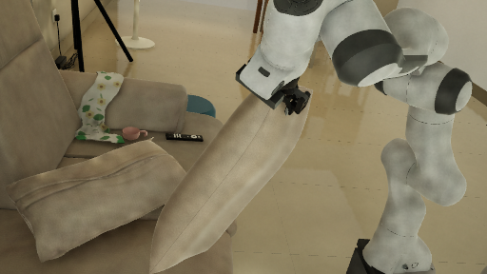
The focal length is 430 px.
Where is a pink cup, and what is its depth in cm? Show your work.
Position in the image: (134, 133)
Endpoints: (122, 133), (147, 133)
Span in pixels = 147 - 122 = 25 px
Actual span ≈ 10.0 cm
Distance = focal length * actual span / span in pixels = 430 * 10.0 / 25 = 172.0 cm
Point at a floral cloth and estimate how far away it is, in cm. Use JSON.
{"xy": [98, 92], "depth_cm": 179.1}
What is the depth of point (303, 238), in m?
2.045
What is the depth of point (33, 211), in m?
1.144
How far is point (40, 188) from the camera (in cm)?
119.2
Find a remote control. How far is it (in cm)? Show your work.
Position in the image: (168, 136)
Endpoints: (165, 136), (202, 138)
Span in pixels = sqrt((202 - 165)^2 + (138 - 136)^2) = 37 px
Actual span ≈ 15.6 cm
Distance = focal length * actual span / span in pixels = 430 * 15.6 / 37 = 181.3 cm
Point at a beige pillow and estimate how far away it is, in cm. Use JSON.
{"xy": [204, 194], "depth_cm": 94.2}
